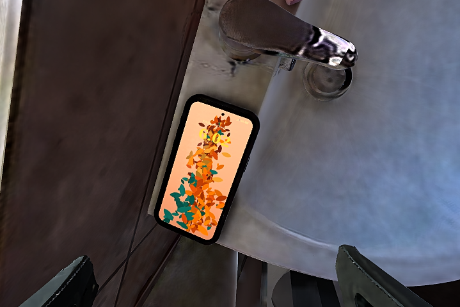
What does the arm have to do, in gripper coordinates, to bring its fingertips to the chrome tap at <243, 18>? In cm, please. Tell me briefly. It's 2.2 centimetres right, 8.5 centimetres up and 11.7 centimetres forward.
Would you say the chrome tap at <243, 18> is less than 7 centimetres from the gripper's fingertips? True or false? false
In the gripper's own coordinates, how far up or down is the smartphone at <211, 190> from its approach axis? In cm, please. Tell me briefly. It's 8.9 centimetres down.
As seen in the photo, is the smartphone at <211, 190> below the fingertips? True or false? False.
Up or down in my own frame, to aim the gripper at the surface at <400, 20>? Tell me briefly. The gripper should go up.
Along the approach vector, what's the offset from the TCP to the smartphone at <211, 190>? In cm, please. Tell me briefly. 15.3 centimetres forward.
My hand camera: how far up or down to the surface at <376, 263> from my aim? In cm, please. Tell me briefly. 15.0 centimetres down in the tool frame.
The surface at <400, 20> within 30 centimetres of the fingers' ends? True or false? false
